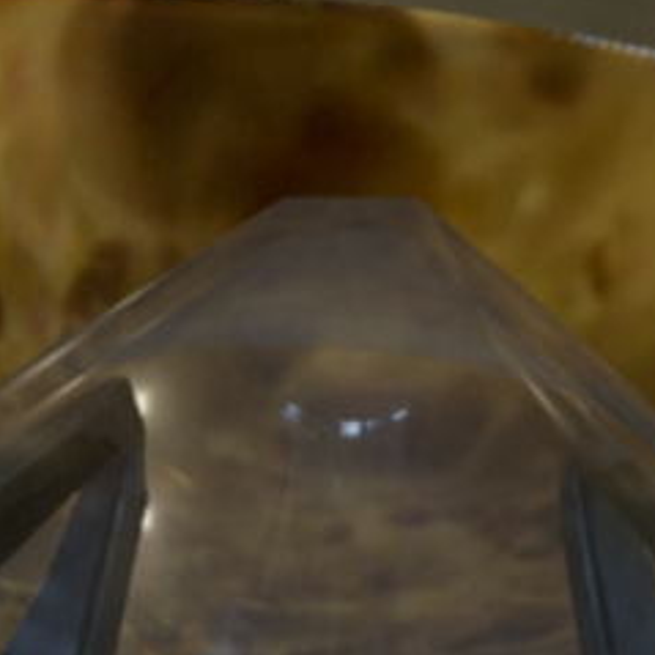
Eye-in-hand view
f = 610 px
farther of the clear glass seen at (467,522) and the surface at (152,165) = surface at (152,165)
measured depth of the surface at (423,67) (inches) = 6
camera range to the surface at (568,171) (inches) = 6
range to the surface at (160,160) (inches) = 6
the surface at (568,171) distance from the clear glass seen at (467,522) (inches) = 4
